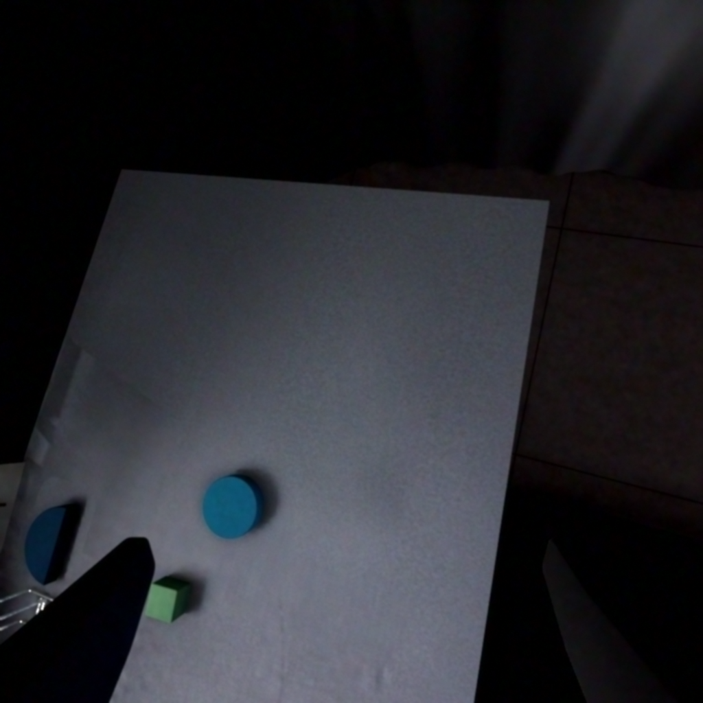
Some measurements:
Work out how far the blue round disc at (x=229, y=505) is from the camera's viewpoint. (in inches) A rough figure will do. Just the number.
15
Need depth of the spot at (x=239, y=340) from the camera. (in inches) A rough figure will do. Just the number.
16
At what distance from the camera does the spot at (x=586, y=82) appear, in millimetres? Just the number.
817
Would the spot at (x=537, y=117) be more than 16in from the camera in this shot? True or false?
True
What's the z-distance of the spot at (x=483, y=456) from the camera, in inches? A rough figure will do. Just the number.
14
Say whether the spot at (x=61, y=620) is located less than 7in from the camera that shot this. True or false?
True
